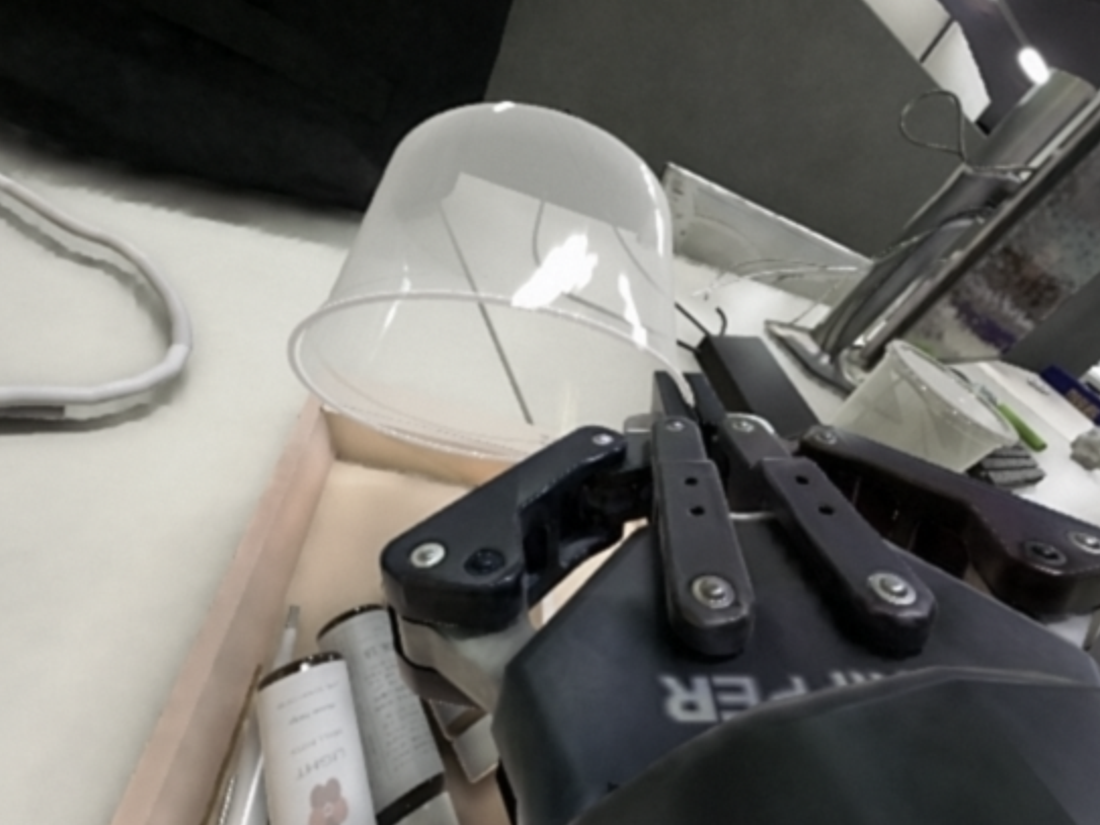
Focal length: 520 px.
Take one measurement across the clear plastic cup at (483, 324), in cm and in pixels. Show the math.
True size ≈ 12.4 cm
Opposite edges: (457, 109), (500, 459)
Size in the image = √((500 - 457)² + (459 - 109)²) = 353 px
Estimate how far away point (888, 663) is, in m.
0.069
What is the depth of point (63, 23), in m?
0.276
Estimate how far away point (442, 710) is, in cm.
17.9
